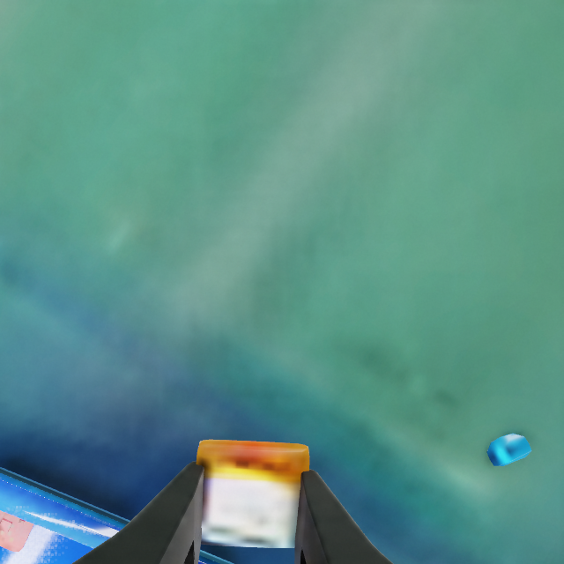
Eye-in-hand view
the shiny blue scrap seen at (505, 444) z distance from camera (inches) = 7.0
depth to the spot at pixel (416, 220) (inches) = 6.5
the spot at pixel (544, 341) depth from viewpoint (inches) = 6.8
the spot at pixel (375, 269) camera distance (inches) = 6.6
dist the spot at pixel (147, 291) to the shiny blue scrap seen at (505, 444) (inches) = 4.8
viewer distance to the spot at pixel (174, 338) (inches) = 6.7
